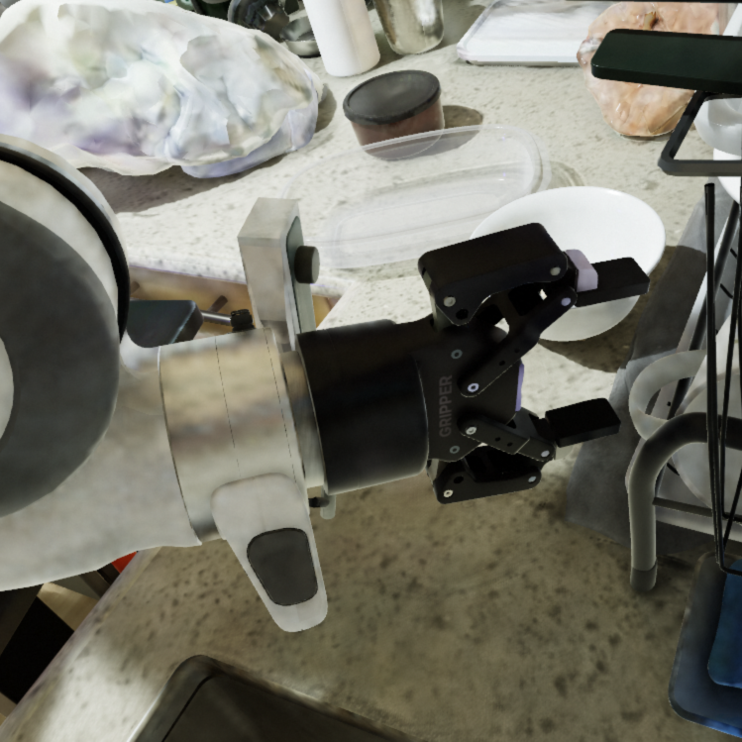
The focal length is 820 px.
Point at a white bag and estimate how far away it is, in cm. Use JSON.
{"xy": [129, 52], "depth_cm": 82.8}
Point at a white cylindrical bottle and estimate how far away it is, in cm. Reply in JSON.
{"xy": [349, 12], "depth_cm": 99.9}
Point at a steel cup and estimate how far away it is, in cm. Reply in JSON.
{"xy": [421, 25], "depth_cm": 103.3}
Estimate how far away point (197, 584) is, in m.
0.524
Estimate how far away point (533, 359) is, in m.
0.617
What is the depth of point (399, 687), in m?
0.451
